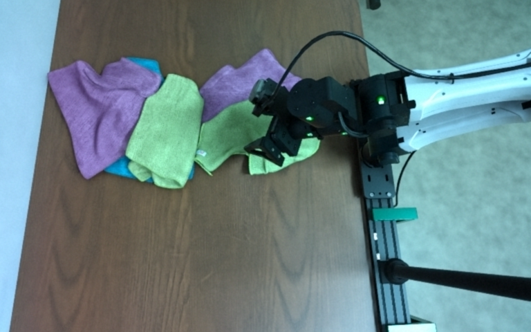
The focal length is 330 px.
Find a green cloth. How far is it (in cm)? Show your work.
Position in the image: (169, 126)
Edge pixels: (152, 179), (183, 76)
Size in pixels = sqrt((183 - 152)^2 + (179 - 76)^2) = 108 px
True size ≈ 25.7 cm
Depth = focal length * true size / size in pixels = 330 * 25.7 / 108 = 78.5 cm
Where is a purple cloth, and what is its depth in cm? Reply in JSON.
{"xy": [96, 102], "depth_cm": 75.0}
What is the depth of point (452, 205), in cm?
151.4
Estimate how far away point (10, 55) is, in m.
0.676
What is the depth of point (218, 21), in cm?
86.5
